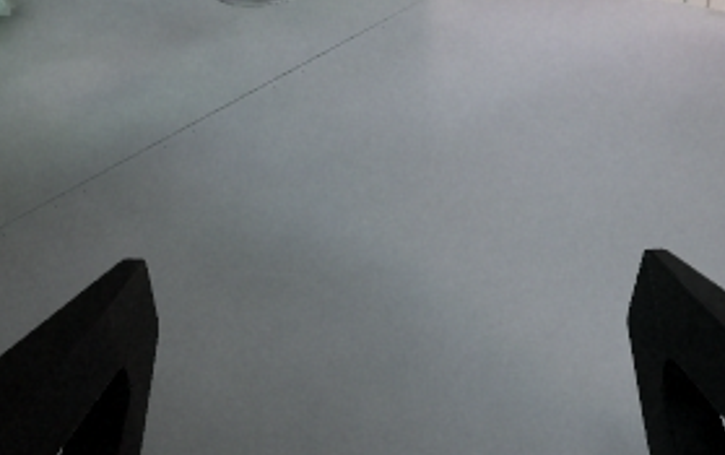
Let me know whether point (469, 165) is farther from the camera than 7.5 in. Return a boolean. True
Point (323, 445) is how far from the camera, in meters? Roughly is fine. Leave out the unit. 0.28
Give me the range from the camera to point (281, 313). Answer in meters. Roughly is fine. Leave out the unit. 0.33
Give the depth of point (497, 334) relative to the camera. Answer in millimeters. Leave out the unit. 312
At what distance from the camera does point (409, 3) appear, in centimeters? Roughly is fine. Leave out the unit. 59
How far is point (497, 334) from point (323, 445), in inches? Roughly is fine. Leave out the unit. 3
